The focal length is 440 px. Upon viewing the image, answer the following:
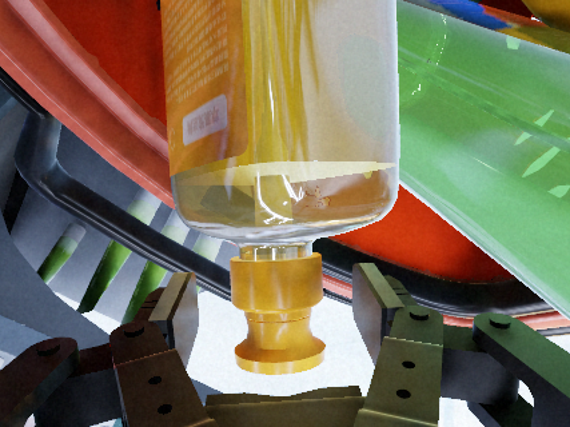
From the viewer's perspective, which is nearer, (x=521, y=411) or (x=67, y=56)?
(x=521, y=411)

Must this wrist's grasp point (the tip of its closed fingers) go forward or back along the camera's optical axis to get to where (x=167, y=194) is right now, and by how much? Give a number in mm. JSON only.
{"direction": "forward", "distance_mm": 54}

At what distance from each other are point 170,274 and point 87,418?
725 mm

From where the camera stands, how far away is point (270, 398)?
0.283 ft

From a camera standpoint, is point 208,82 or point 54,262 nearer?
point 208,82

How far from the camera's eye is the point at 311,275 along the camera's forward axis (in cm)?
15.7

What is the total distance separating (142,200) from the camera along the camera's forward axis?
53.4 centimetres

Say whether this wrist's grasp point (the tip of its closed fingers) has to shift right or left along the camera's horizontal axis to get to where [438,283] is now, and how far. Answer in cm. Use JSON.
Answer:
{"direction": "right", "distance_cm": 8.3}

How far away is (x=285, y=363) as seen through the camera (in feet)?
0.498

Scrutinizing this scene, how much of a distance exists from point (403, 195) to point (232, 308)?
45.63 inches

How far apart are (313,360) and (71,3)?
0.164 m

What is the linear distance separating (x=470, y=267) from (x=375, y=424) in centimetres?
19.1

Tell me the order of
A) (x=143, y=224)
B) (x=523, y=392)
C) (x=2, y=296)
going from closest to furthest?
1. (x=143, y=224)
2. (x=2, y=296)
3. (x=523, y=392)

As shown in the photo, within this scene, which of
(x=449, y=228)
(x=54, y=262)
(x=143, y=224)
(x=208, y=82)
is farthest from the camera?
(x=54, y=262)

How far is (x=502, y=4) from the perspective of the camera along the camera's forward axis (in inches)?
13.26

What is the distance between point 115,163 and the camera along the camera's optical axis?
19.8 cm

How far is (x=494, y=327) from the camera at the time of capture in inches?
4.15

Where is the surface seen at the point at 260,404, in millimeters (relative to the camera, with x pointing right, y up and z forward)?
(-5, -37, 83)

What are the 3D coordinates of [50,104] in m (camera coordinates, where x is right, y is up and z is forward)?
(-0.095, 0.044, 0.177)

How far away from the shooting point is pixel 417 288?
222 millimetres

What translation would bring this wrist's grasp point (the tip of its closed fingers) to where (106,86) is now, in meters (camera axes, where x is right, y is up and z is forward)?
(-0.072, 0.082, 0.029)

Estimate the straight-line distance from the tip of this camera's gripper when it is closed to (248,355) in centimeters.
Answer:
2.4

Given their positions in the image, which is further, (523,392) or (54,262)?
(523,392)

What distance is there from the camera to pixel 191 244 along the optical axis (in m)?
0.686

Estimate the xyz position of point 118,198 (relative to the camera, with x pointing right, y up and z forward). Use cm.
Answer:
(-24.1, 2.2, 63.0)

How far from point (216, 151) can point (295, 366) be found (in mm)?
79

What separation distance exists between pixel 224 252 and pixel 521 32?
1.917 feet
